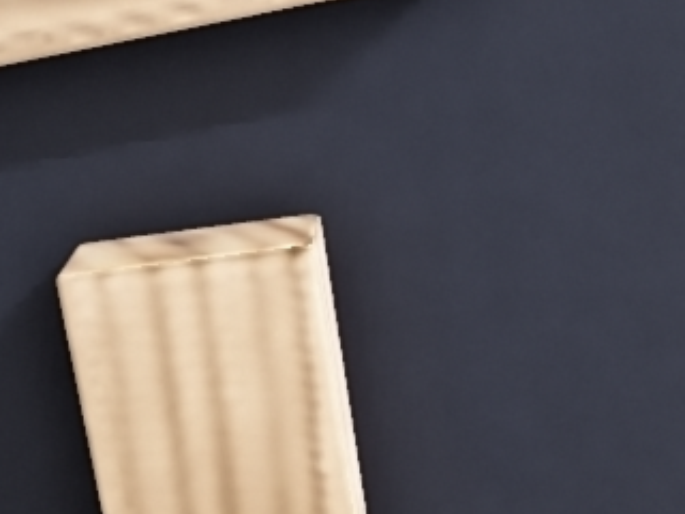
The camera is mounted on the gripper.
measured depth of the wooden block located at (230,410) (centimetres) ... 15.3
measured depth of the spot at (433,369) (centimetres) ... 16.2
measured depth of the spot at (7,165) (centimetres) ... 15.9
